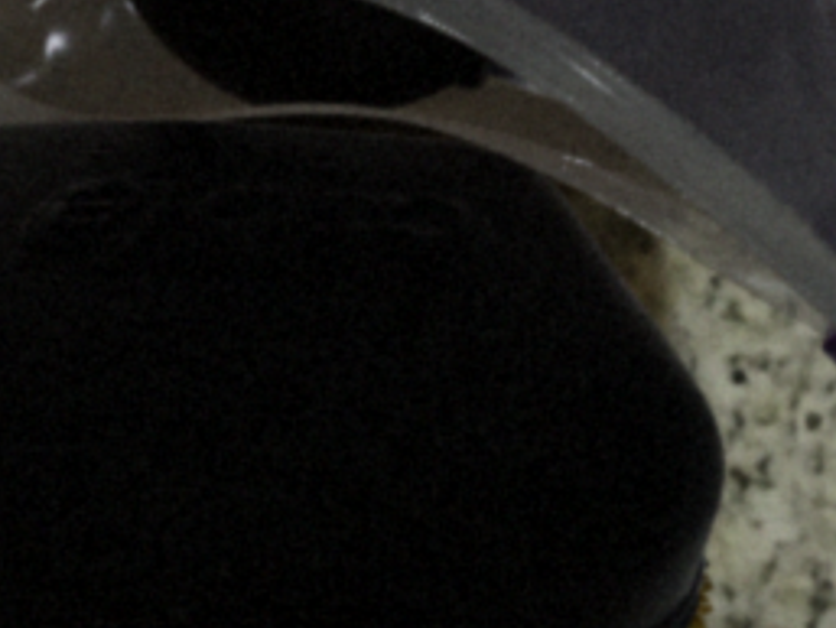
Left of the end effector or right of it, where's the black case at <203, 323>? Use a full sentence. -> To grasp the black case, the jaws have to slide left.
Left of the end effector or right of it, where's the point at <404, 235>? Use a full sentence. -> To grasp the point at <404, 235>, the jaws have to slide right.
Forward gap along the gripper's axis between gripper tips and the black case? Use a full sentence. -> Along the gripper's pointing direction, the black case lies ahead of the fingertips by 0.6 inches.
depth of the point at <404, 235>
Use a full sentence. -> The depth of the point at <404, 235> is 4.6 inches.
